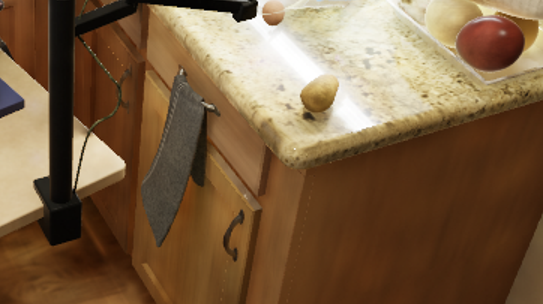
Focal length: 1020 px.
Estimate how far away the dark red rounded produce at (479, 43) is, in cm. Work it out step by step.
Physical size ≈ 11.3 cm
Edge pixels: (454, 43), (525, 43)
Apparent size = 525 - 454 = 71 px
Distance from the camera = focal length * physical size / apparent size = 1020 * 11.3 / 71 = 162.3 cm
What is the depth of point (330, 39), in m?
1.769
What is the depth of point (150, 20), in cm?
195.4
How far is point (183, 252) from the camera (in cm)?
210.0
